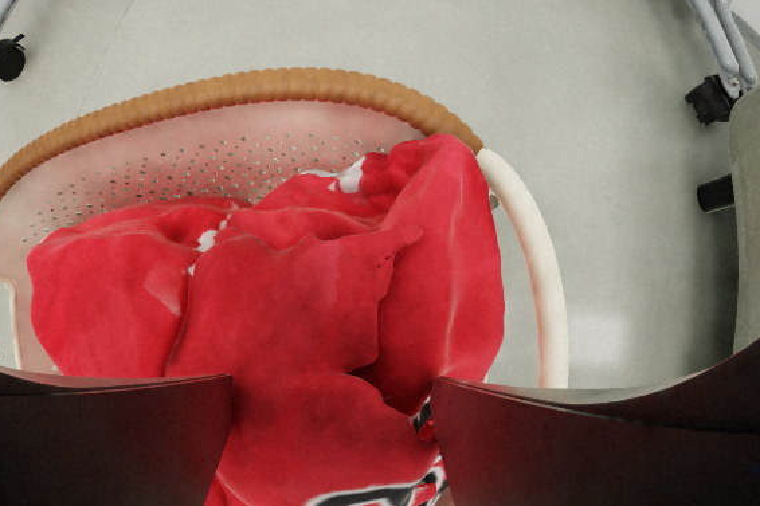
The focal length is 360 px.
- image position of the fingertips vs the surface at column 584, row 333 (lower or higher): Lower.
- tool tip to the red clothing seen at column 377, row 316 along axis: 0.7 centimeters.
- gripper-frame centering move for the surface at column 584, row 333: 21.0 centimeters to the right and 10.8 centimeters down.
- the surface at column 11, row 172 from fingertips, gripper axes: 17.5 centimeters to the left, 5.7 centimeters up and 5.9 centimeters forward.
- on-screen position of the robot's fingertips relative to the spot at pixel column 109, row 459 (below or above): Above.
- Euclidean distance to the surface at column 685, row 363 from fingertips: 41.4 centimeters.
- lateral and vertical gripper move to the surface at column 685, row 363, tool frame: 37.0 centimeters to the right and 15.4 centimeters down.
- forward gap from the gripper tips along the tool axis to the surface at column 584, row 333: 13.3 centimeters.
